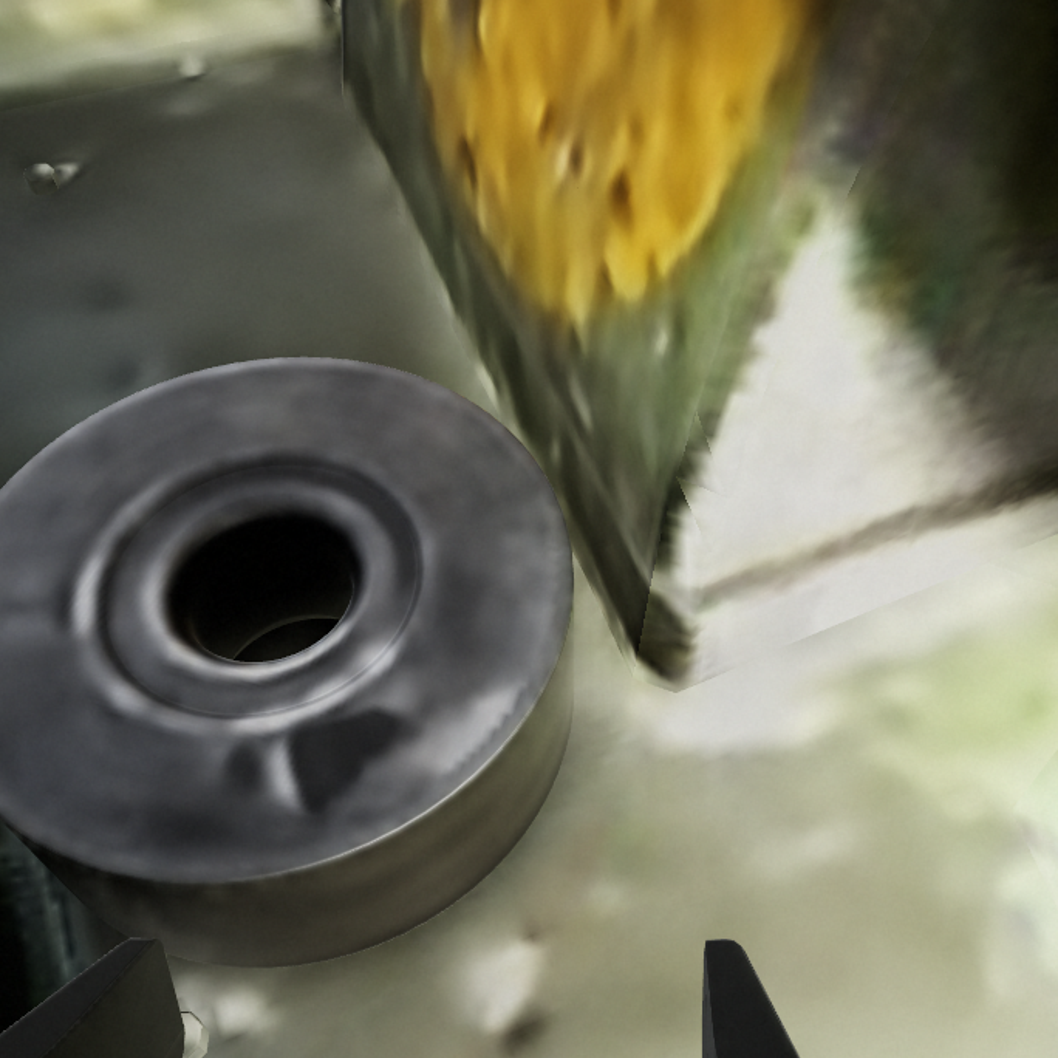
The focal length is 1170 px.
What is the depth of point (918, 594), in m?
0.229
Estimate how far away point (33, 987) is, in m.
0.186
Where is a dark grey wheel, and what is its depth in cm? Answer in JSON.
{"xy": [167, 755], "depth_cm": 16.5}
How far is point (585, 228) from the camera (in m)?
0.193
